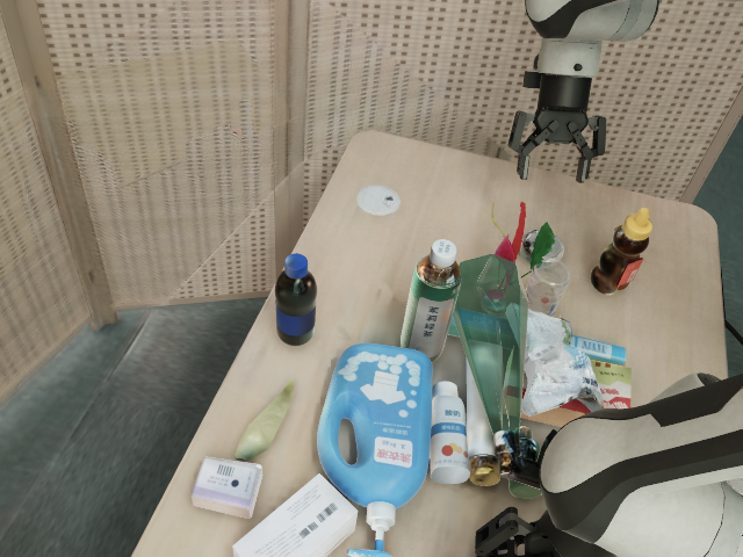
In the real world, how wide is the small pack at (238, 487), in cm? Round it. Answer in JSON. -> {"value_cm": 7}
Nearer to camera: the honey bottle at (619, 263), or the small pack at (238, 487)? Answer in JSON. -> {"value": "small pack"}
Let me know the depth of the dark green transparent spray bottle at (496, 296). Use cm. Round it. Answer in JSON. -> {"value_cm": 91}
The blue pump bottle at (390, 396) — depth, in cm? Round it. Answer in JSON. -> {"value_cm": 90}
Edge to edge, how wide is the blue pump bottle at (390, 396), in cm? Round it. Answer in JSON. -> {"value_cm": 14}
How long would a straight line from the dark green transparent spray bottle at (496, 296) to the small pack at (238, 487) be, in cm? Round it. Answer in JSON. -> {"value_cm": 39}
